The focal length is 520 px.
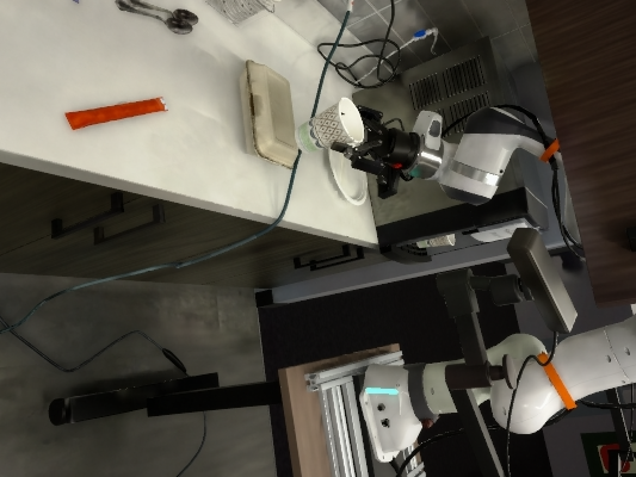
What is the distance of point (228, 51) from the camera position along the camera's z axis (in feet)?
3.84

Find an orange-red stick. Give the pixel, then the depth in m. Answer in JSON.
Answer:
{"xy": [72, 117], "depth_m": 0.762}

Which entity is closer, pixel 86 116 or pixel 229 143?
pixel 86 116

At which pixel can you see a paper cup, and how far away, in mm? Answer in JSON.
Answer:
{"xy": [332, 123], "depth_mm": 962}

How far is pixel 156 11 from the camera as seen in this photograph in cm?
99.2

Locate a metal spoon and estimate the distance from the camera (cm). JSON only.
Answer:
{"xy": [178, 26], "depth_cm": 102.7}

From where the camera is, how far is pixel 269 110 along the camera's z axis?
111.6 cm

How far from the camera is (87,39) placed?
828 millimetres

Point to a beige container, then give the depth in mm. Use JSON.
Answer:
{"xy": [260, 128], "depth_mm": 1105}

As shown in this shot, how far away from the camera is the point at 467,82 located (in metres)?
1.53

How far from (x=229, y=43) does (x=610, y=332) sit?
98.6 centimetres

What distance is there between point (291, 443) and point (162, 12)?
89.1 centimetres

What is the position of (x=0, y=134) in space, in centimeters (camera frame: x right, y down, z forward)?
(-41.5, -13.7, 66.5)

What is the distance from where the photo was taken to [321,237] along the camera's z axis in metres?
1.52

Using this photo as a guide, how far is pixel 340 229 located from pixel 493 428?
0.62 meters

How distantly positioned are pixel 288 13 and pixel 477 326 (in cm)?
105.1

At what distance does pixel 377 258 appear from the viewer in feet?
6.56

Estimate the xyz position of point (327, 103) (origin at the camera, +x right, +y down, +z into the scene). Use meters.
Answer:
(0.028, -0.405, 1.562)

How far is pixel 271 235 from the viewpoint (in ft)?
4.62

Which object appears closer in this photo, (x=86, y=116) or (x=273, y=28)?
(x=86, y=116)

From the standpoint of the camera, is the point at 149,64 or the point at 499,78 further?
the point at 499,78
